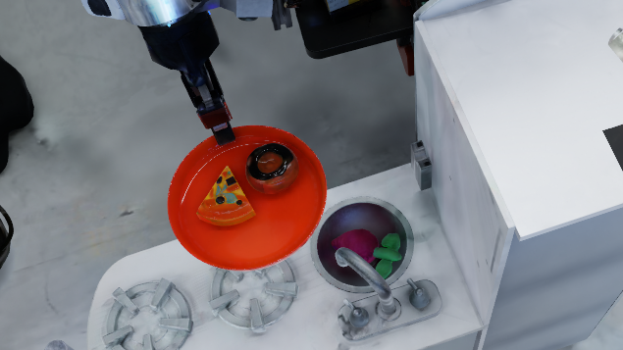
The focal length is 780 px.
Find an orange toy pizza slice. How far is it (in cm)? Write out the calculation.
Position in the image: (222, 201)
Endpoints: (198, 215), (242, 190)
Apparent span = √((242 - 198)² + (215 - 190)²) = 51 px
True span ≈ 5.7 cm
Distance from the camera = focal length × true span / apparent span = 780 × 5.7 / 51 = 87.2 cm
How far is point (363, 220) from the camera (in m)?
1.28
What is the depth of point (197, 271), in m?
1.24
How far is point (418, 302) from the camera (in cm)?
114.7
